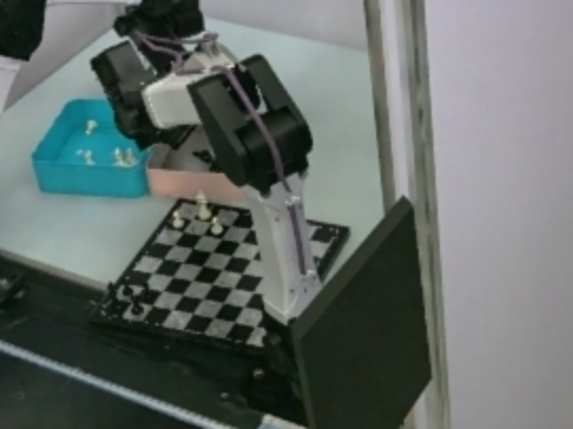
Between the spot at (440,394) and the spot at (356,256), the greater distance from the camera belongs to the spot at (440,394).
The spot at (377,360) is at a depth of 90 centimeters.
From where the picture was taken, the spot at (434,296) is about 101 centimeters away.
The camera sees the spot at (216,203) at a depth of 200 centimeters.
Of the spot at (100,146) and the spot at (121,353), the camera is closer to the spot at (121,353).
